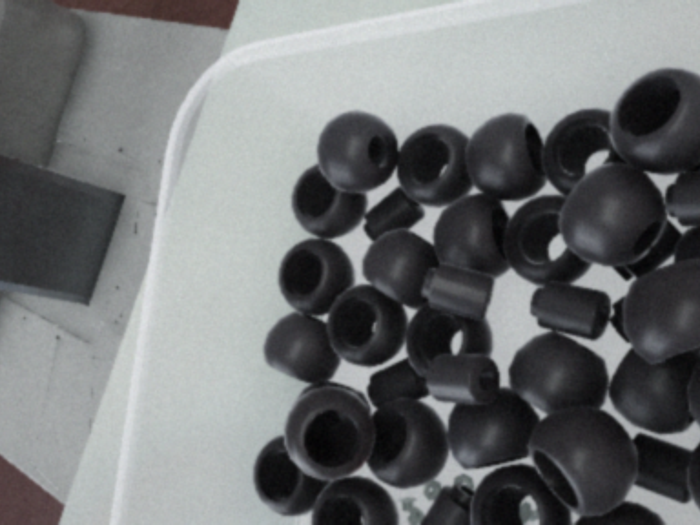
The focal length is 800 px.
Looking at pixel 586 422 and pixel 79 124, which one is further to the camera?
pixel 79 124

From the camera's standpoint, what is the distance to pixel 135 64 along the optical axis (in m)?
0.862

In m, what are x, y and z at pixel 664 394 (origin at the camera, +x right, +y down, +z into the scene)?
(0.050, 0.021, 0.129)

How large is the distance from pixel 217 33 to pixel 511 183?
69.7 centimetres

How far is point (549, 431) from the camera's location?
0.425 ft

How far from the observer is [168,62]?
32.77 inches

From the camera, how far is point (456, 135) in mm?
165

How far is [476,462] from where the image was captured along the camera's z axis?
145 mm

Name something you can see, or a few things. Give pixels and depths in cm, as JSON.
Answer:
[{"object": "black ring", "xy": [298, 341], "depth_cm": 17.2}]

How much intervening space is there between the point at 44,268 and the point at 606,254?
0.735 meters

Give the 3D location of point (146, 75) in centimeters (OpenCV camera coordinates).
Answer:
(-21.5, -19.8, 85.0)

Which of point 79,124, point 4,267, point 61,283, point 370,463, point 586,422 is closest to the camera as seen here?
point 586,422

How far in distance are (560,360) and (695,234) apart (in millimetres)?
30

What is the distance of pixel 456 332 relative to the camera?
169 millimetres

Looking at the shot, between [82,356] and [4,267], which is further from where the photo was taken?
[82,356]

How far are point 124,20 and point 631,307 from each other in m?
0.864

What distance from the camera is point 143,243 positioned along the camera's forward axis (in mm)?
802

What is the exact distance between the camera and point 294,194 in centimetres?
18.5
